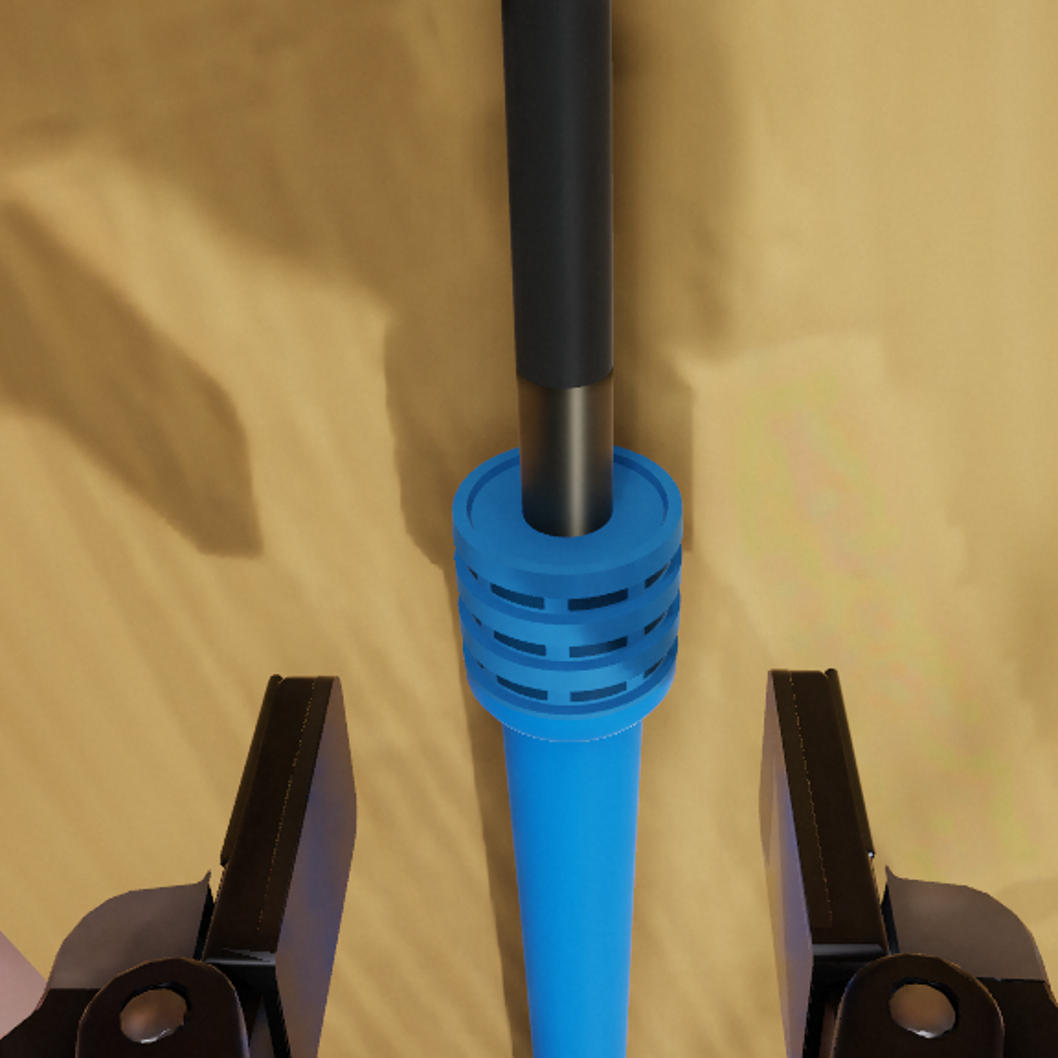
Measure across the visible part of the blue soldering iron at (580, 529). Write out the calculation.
Actual span ≈ 2.3 cm
Edge pixels: (452, 529), (683, 529)
Span in the image = 683 - 452 = 231 px
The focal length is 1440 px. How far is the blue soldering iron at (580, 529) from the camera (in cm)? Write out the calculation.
Distance = focal length · actual span / span in the image = 1440 · 2.3 / 231 = 14.3 cm
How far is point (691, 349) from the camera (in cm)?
15.3
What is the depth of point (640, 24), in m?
0.135
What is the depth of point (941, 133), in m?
0.140
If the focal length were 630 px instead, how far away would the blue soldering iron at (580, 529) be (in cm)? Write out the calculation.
Distance = focal length · actual span / span in the image = 630 · 2.3 / 231 = 6.3 cm
